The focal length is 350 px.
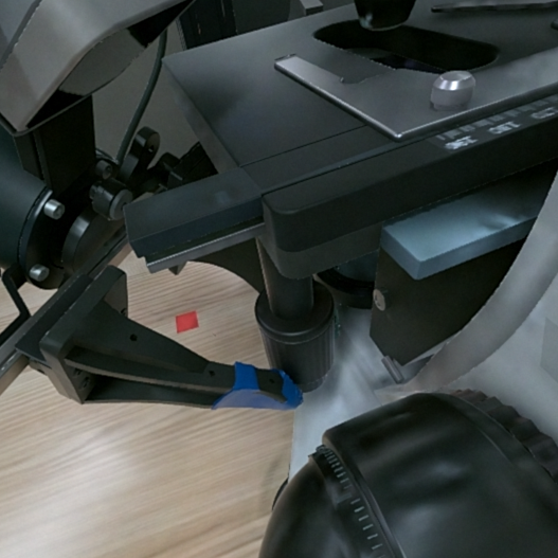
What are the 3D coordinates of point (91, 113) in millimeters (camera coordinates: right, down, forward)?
(-57, -50, 107)

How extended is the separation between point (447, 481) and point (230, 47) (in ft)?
0.556

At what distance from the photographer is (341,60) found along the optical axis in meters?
0.118

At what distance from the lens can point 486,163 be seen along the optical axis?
7.4cm

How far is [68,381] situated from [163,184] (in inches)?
3.22

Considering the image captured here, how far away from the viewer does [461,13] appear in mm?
137

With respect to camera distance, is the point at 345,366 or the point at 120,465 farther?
the point at 120,465

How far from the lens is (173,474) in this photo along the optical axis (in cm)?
20.8

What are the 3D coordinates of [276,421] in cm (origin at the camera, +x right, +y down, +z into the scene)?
(-0.2, 9.5, 22.5)

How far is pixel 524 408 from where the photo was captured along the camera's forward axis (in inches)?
2.86

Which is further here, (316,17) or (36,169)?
(316,17)

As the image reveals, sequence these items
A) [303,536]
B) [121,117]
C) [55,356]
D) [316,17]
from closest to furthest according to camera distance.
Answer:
[303,536]
[55,356]
[316,17]
[121,117]

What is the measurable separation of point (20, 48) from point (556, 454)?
4.81 inches

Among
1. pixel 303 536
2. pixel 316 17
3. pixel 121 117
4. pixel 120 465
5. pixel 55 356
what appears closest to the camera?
pixel 303 536

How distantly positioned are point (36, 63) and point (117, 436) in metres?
0.233

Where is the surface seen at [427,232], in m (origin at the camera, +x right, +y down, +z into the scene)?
(0.030, -0.009, 0.073)

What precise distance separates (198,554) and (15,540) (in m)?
0.115

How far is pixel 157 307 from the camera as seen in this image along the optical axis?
12.33 inches

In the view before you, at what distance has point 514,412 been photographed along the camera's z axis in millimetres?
74

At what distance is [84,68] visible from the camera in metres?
0.069

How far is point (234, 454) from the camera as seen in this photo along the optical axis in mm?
213

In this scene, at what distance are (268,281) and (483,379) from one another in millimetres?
59

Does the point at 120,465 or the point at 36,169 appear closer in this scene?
the point at 36,169
